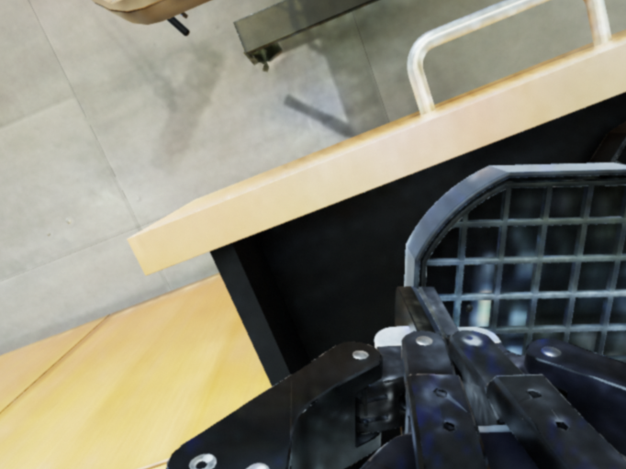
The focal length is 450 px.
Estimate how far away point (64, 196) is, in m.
1.010
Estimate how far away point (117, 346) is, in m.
0.709
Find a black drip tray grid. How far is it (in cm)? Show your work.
Location: (461, 222)
Endpoints: (548, 332), (570, 179)
Apparent span = √((570 - 548)² + (332 - 179)²) = 155 px
Actual span ≈ 5.8 cm
Distance = focal length × actual span / apparent span = 450 × 5.8 / 155 = 16.8 cm
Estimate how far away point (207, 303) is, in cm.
74.7
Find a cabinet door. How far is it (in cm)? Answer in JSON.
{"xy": [206, 362], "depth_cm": 51.5}
